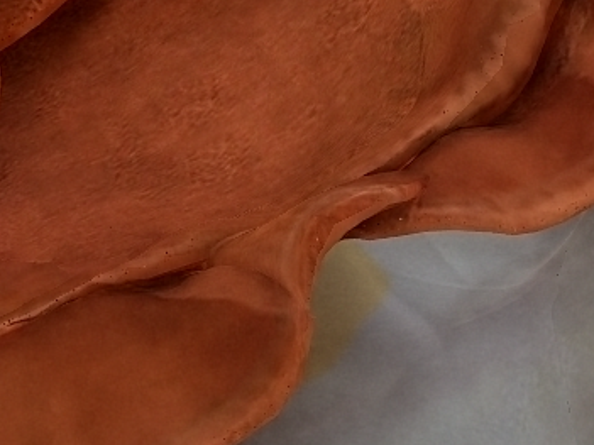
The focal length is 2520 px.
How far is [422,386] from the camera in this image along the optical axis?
0.618 metres

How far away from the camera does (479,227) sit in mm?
552

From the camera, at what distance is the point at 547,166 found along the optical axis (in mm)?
562

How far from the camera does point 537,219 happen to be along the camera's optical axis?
553 millimetres

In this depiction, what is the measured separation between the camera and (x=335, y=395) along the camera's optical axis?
0.616 metres

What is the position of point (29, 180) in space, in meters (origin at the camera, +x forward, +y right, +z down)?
(0.648, -0.068, -0.011)

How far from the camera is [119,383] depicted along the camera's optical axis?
55.4 centimetres

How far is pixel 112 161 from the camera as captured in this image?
0.645m

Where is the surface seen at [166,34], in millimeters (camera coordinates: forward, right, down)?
(684, -35, -51)

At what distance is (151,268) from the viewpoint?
56.8 cm

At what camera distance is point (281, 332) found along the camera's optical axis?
21.43 inches

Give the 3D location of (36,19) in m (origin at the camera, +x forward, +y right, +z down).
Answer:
(0.678, -0.070, -0.054)
